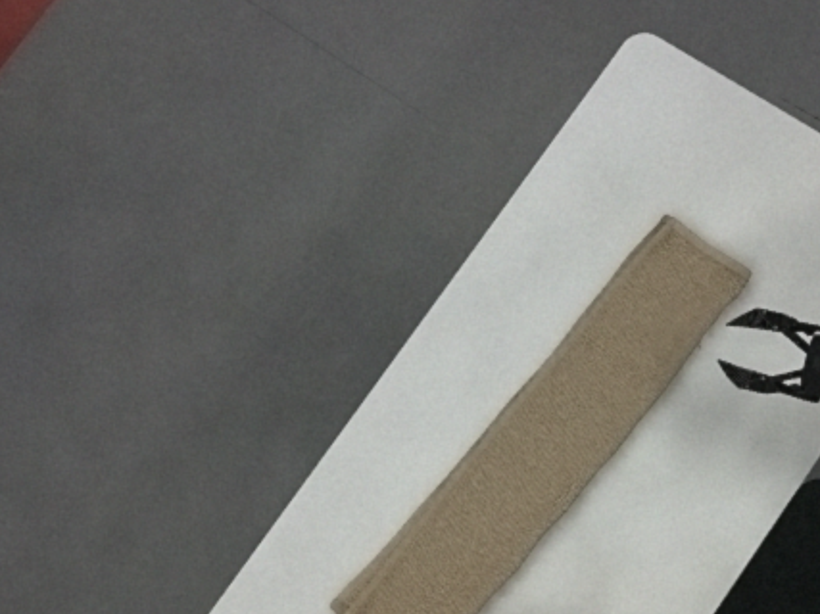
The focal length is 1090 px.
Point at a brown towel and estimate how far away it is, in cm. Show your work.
Pixel: (540, 461)
Edges: (499, 414), (584, 487)
Size in pixels = √((584 - 499)² + (487 - 414)²) = 112 px
Physical size ≈ 16.6 cm
Depth = focal length · physical size / size in pixels = 1090 · 16.6 / 112 = 161.6 cm
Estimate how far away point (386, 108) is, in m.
2.595
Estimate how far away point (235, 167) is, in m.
2.608
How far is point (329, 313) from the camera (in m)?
2.518
